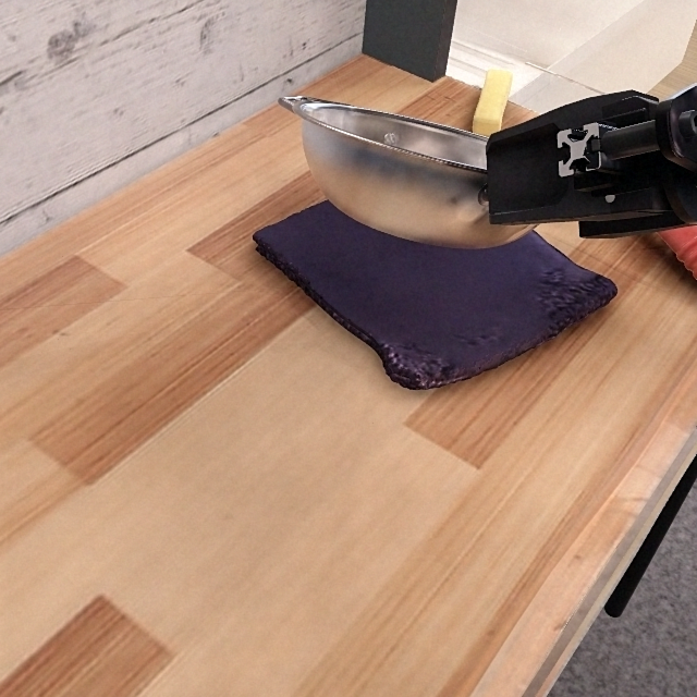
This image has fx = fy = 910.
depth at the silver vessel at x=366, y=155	257mm.
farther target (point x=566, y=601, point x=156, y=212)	Point x=156, y=212.
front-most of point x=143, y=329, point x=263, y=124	Point x=143, y=329.
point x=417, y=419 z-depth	314mm.
